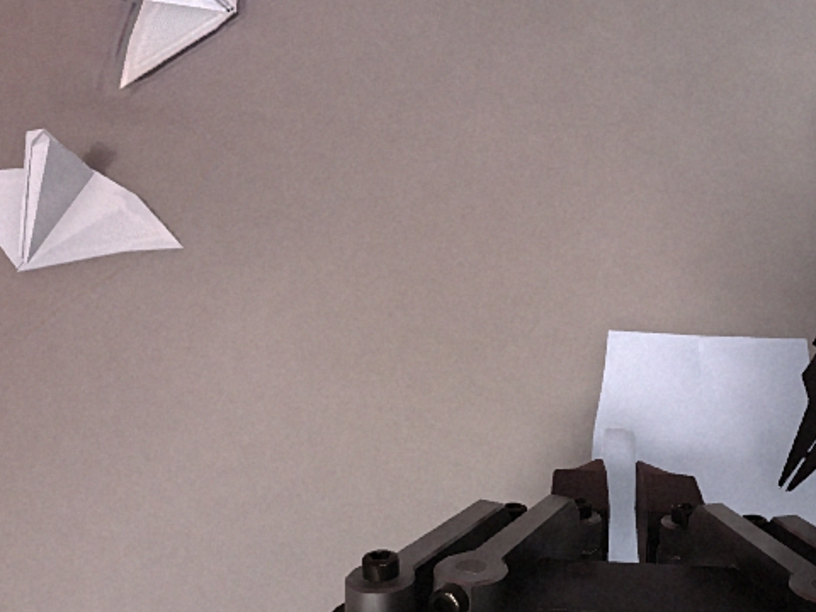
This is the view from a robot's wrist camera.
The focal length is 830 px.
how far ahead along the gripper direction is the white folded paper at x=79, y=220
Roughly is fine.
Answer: ~0.06 meters
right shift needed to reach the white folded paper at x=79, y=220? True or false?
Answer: false
